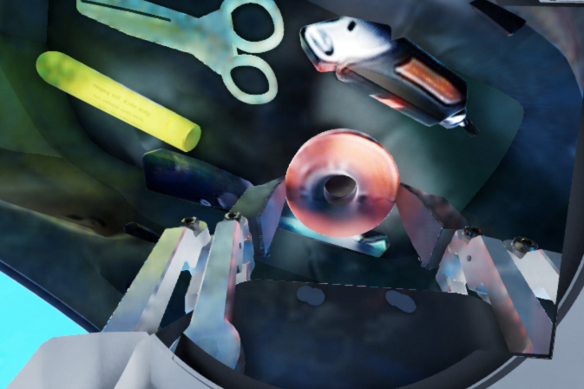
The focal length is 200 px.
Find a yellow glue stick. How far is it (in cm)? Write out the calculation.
Location: (116, 106)
Edges: (134, 125), (148, 98)
Apparent span = √((148 - 134)² + (125 - 98)²) = 30 px
Real span ≈ 2.4 cm
Distance from the camera = focal length · real span / apparent span = 200 · 2.4 / 30 = 16.0 cm
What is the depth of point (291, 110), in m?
0.169
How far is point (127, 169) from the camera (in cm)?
19.0
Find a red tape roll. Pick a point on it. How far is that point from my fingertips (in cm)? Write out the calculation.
Where the fingertips would meet: at (340, 179), depth ≈ 13.4 cm
Red tape roll: at (332, 217), depth ≈ 13.0 cm
Forward = object depth - fingertip depth = 13.0 - 13.4 = -0.4 cm
Right of the fingertips ≈ -0.5 cm
Down from the fingertips ≈ 2.4 cm
Straight-line distance = √(forward² + right² + down²) = √((-0.4)² + (-0.5)² + 2.4²) = 2.5 cm
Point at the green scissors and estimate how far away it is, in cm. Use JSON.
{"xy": [219, 48], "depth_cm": 14.6}
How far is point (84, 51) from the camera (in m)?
0.156
